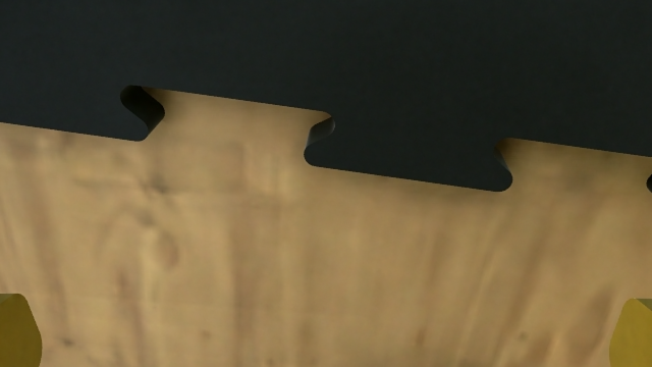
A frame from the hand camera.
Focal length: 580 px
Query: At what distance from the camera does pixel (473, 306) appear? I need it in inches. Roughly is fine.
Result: Approximately 9 inches
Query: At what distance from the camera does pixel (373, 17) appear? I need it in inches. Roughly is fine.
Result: Approximately 7 inches
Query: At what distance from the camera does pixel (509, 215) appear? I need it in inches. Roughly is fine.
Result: Approximately 8 inches
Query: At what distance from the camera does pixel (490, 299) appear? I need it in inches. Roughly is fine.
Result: Approximately 9 inches
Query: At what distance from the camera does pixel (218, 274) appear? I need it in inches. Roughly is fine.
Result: Approximately 9 inches
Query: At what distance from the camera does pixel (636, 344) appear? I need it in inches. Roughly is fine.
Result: Approximately 4 inches
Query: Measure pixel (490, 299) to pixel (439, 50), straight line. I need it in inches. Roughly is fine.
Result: Approximately 4 inches
